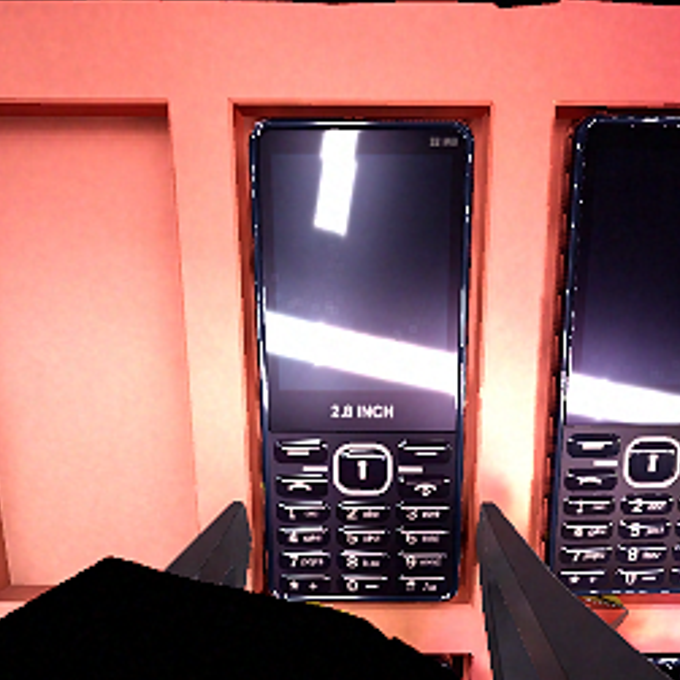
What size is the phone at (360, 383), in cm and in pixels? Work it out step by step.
Actual size ~ 12.5 cm
Opposite edges: (360, 119), (360, 601)
Size in the image = 601 - 119 = 482 px
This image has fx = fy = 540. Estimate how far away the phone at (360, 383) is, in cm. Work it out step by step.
Depth = focal length * actual size / size in the image = 540 * 12.5 / 482 = 14.0 cm
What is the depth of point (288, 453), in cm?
14.4
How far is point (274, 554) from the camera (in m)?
0.150
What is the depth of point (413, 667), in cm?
1.7
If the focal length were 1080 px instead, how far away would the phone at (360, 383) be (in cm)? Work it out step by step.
Depth = focal length * actual size / size in the image = 1080 * 12.5 / 482 = 28.0 cm
